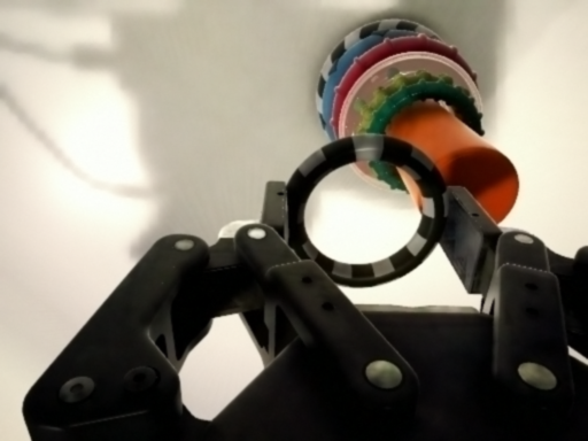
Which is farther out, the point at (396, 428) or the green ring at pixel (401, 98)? The green ring at pixel (401, 98)
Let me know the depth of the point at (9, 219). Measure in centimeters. 40.1 centimeters
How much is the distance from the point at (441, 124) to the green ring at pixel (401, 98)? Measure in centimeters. 3.4 centimeters
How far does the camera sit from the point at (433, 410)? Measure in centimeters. 7.6 centimeters
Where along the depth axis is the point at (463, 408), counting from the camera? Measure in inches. 3.0 inches
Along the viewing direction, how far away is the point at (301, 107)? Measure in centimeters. 35.6 centimeters
